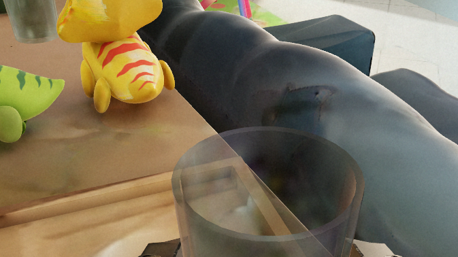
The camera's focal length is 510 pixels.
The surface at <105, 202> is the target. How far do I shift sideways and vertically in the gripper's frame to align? left by 11.8 centimetres, down by 1.7 centimetres
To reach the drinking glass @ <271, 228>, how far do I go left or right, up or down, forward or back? right by 0.4 centimetres, up by 0.4 centimetres, forward by 0.7 centimetres
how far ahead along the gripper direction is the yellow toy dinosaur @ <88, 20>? 28.2 centimetres
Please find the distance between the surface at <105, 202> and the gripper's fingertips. 20.1 centimetres
